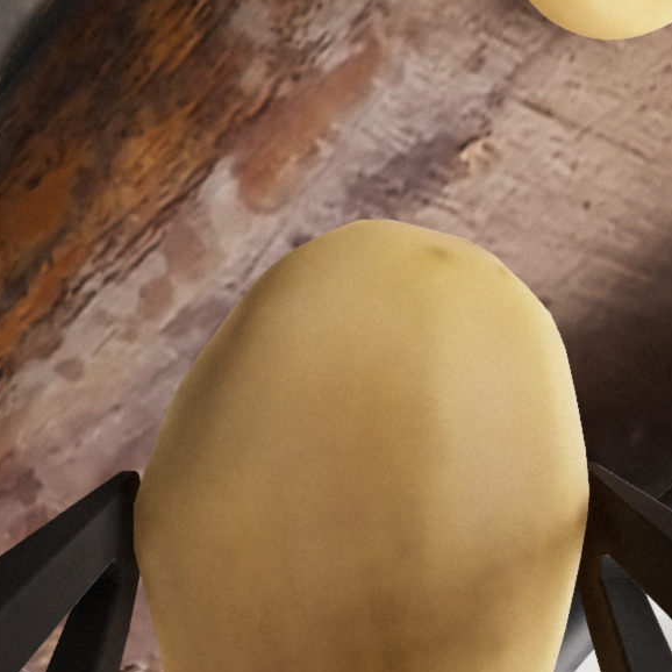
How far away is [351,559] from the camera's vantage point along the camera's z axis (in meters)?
0.083

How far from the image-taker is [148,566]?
0.102 meters

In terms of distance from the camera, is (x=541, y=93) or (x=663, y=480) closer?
(x=541, y=93)

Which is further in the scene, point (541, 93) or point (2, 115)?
point (2, 115)

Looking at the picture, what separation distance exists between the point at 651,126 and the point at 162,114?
0.153 m

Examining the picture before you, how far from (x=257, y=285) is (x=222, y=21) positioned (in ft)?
0.462

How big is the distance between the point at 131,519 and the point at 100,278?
0.420 ft

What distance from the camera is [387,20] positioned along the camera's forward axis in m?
0.194

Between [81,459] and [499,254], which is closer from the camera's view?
[499,254]

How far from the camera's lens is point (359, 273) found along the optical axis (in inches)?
3.64

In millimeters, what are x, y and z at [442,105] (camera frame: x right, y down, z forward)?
(32, -70, 197)

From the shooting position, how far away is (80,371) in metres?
0.223

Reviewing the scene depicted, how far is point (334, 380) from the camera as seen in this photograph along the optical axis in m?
0.087

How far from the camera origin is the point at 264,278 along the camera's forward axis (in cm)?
10.2

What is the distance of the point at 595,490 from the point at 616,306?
125mm

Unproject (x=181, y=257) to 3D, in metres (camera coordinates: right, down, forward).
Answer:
(-0.050, -0.026, 0.212)

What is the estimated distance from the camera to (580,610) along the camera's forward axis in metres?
0.180
